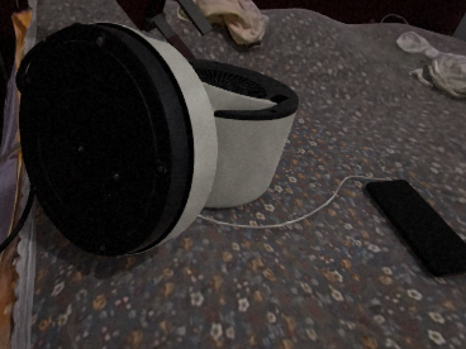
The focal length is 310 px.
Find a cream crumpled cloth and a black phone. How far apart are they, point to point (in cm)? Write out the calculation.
Cream crumpled cloth: at (246, 19), depth: about 67.1 cm
Black phone: at (431, 245), depth: about 36.2 cm
Offset in the image plane: about 46.3 cm
Depth offset = 67.1 - 36.2 = 30.9 cm
Total distance = sqrt(offset in the image plane^2 + depth offset^2) = sqrt(46.3^2 + 30.9^2) = 55.7 cm
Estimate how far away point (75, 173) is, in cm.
26.8
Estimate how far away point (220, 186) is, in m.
0.35
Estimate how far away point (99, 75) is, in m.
0.23
